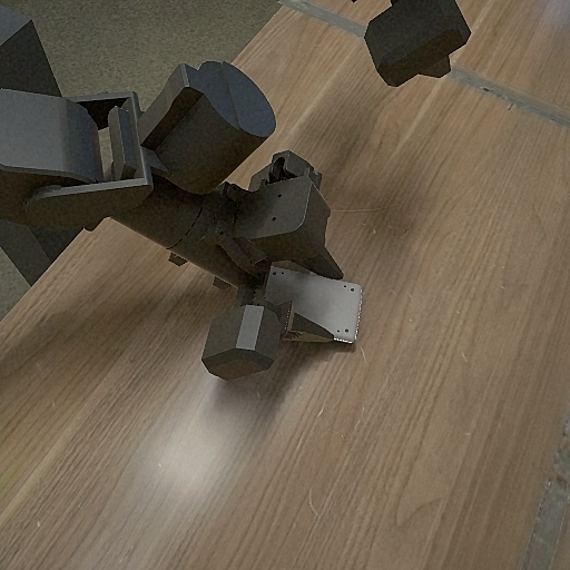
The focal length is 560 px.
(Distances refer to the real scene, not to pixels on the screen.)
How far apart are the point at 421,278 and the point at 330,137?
0.607ft

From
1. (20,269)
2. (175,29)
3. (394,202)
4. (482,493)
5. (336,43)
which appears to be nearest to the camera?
(482,493)

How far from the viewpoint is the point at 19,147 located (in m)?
0.307

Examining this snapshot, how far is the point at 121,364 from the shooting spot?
46.7cm

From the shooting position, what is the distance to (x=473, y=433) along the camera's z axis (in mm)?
457

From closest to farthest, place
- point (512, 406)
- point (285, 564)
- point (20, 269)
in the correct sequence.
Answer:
1. point (285, 564)
2. point (512, 406)
3. point (20, 269)

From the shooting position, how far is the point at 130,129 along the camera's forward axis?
1.129 ft

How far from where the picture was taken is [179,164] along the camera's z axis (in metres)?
0.338

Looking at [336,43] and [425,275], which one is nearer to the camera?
[425,275]

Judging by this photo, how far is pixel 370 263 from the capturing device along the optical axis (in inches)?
20.69

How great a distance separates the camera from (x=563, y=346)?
0.497m

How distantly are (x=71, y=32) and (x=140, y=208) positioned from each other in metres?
1.822

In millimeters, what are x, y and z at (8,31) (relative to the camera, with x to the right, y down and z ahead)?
(-317, -290, 641)

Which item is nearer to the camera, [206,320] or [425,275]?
[206,320]

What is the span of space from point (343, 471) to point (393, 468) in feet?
0.131

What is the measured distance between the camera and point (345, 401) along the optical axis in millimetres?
464

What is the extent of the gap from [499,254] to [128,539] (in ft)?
1.335

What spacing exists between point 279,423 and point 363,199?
239 mm

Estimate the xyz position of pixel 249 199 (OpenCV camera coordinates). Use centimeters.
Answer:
(-2.5, -6.1, 39.9)

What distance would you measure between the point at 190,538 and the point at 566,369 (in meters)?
0.342

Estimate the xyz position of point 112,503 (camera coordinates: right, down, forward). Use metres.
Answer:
(-0.128, 0.163, 0.418)

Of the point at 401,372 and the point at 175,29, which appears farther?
the point at 175,29

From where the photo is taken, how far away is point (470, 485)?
17.26 inches
